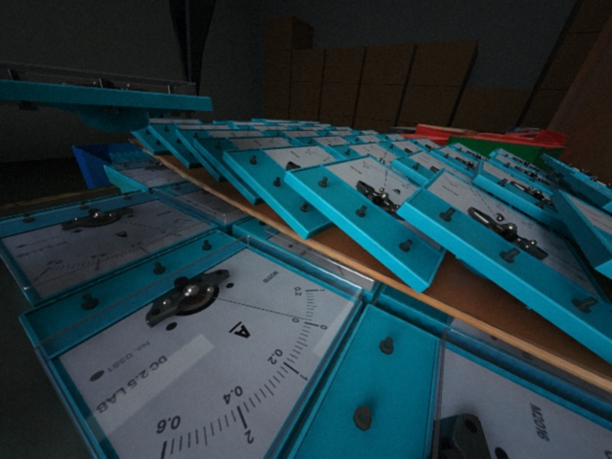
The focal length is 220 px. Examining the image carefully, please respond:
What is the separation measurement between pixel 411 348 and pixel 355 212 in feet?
0.23

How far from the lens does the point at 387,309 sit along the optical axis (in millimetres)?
118

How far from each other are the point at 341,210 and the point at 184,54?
171mm

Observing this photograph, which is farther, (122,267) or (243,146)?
(243,146)

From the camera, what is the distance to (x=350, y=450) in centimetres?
6.3

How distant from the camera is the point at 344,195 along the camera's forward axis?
134mm

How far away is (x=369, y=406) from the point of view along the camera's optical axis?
0.07m

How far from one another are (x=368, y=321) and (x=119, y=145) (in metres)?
1.46

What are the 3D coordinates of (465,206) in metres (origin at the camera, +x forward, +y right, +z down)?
(0.129, 0.093, -0.014)

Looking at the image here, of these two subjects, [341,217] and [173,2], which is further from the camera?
[173,2]

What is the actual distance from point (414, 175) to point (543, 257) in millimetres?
106

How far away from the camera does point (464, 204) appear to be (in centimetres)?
13.1

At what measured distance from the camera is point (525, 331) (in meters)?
0.09

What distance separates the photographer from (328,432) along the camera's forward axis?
0.07 meters

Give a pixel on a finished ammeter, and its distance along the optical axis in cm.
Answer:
(346,192), 13.7 cm

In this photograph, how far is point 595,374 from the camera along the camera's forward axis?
7.4cm

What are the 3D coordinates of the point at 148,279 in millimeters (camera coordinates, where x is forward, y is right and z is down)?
(113, -81, 26)

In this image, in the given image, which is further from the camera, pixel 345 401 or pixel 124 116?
pixel 124 116
